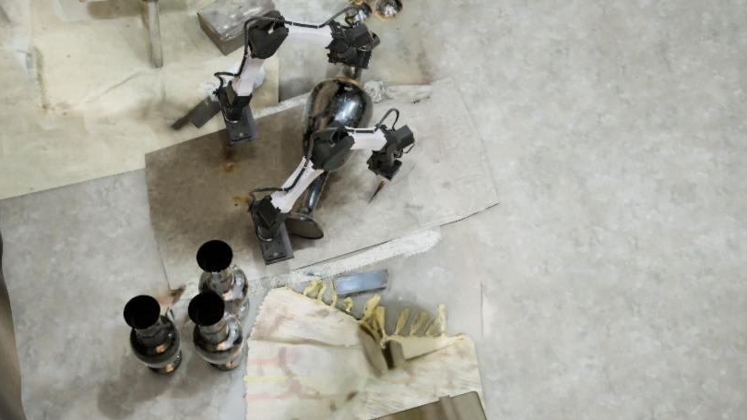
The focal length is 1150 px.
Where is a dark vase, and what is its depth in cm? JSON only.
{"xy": [209, 342], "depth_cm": 343.1}
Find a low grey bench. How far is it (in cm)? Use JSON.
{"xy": [154, 28], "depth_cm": 402.7}
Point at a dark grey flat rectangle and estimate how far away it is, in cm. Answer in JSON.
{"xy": [198, 121], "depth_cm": 399.3}
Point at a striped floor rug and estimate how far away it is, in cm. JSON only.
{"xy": [326, 391], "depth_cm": 358.5}
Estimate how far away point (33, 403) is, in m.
3.601
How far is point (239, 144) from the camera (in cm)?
395.4
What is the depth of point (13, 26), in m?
4.193
